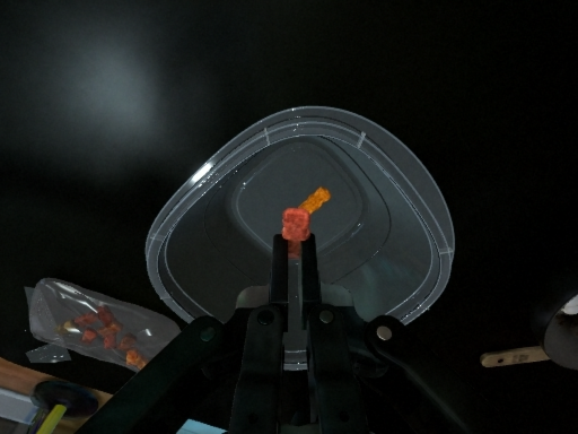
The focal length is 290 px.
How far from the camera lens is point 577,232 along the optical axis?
259mm

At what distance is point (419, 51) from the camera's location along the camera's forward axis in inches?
7.54

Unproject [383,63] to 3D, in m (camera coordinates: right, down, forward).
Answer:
(0.062, -0.101, 0.195)

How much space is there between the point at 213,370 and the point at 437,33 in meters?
0.224

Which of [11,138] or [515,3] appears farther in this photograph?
[11,138]

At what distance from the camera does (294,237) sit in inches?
5.07

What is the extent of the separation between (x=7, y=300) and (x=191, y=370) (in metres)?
0.334

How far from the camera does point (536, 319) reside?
9.56 inches

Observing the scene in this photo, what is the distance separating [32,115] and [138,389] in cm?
22.7

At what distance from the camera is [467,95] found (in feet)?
0.671

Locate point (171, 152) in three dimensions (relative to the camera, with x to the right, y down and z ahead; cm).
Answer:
(-9.0, -4.9, 22.4)

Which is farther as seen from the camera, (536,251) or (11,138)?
(536,251)

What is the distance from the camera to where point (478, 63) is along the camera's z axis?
7.68 inches

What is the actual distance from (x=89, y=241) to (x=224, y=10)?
219 mm

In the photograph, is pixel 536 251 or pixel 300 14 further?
pixel 536 251

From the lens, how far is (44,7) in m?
0.180

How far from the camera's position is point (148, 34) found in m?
0.187

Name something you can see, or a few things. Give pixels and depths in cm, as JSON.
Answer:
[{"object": "orange sweet", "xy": [315, 200], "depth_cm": 23.3}, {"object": "red sweet", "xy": [300, 231], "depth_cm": 12.5}]
